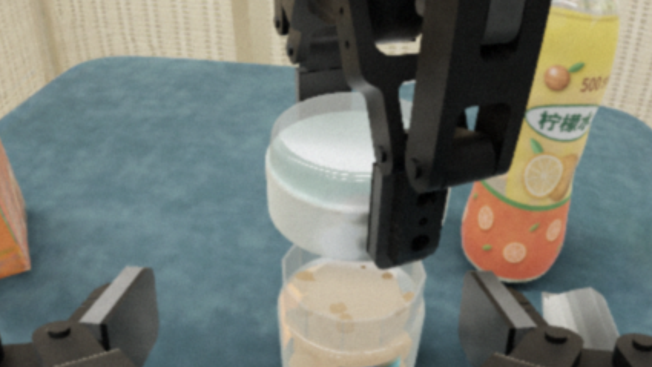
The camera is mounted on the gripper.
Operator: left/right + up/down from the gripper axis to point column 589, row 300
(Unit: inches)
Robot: Go 5.9 inches right and 2.2 inches down.
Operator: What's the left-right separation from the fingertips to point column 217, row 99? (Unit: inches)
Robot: My estimate is 3.9 inches left.
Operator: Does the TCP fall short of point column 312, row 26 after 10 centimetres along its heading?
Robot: no
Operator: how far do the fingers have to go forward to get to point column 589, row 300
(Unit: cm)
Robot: Point column 589, row 300: 10.4 centimetres.
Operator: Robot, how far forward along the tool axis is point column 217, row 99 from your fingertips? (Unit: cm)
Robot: Approx. 42.2 centimetres.
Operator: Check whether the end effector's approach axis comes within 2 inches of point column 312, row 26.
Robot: no
